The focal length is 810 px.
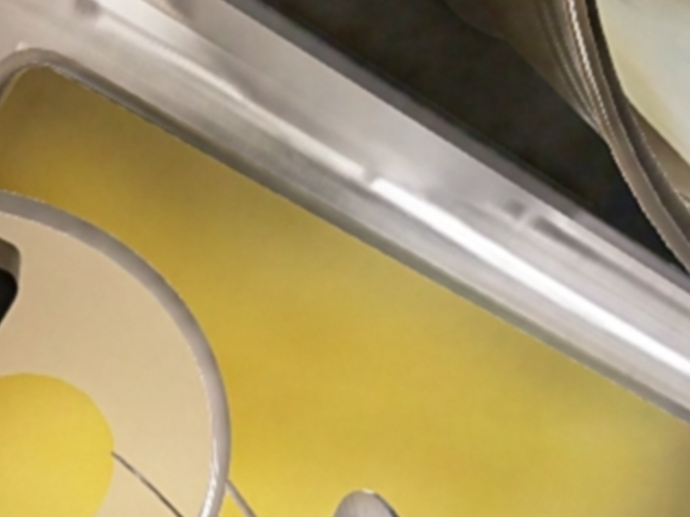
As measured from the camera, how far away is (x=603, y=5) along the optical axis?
1.080ft

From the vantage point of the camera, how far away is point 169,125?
309 mm

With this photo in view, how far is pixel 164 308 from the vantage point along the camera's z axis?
31.6 centimetres

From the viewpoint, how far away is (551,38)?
0.852ft
